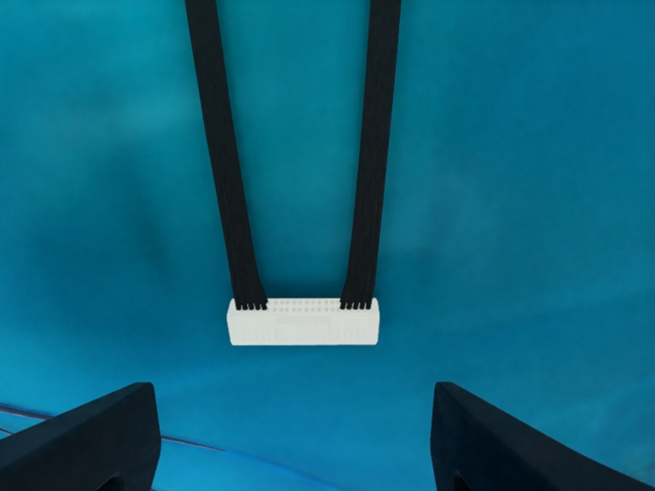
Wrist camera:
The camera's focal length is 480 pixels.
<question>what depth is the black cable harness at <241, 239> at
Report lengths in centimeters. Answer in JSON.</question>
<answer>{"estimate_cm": 8.4}</answer>
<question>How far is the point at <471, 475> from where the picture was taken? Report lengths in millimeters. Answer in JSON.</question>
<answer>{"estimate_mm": 61}</answer>
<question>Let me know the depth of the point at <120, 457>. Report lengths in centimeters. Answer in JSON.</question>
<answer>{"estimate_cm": 6.7}</answer>
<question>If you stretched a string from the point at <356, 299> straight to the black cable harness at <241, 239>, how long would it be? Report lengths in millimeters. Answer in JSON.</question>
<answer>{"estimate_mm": 25}</answer>
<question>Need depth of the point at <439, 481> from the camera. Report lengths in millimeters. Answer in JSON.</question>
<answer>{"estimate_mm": 77}</answer>
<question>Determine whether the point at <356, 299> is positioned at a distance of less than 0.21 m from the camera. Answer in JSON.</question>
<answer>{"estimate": true}</answer>
